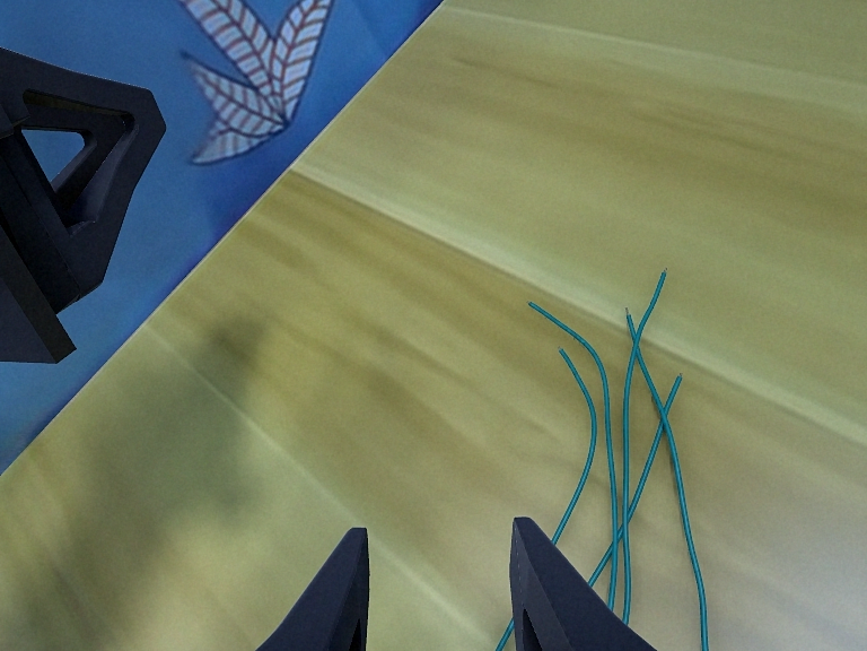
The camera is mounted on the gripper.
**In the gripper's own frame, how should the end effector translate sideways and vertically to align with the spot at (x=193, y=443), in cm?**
The alignment correction needed for the spot at (x=193, y=443) in the gripper's own frame is 12.9 cm to the left and 11.5 cm down.

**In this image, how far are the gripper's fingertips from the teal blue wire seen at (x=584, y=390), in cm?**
Around 16.9 cm to the teal blue wire seen at (x=584, y=390).

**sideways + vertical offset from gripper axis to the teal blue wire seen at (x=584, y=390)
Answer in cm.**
In the end effector's frame, pointing the fingers straight at the teal blue wire seen at (x=584, y=390) calls for a shift of 6.6 cm to the right and 5.6 cm down.

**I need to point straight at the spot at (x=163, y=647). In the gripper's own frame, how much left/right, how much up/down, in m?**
The in-plane displacement from the gripper axis to the spot at (x=163, y=647) amounts to 0.123 m to the left and 0.166 m down.

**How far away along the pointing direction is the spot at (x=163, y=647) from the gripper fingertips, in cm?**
The spot at (x=163, y=647): 10.6 cm.

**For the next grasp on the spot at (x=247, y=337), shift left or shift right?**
Left.

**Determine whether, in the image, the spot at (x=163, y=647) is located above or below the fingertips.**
The spot at (x=163, y=647) appears below the fingertips in the image.

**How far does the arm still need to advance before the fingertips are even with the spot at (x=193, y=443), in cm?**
18.9 cm.

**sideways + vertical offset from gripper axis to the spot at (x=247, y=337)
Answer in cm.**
In the end effector's frame, pointing the fingers straight at the spot at (x=247, y=337) calls for a shift of 10.7 cm to the left and 7.5 cm down.

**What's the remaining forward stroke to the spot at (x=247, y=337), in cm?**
The spot at (x=247, y=337) is 23.6 cm ahead.

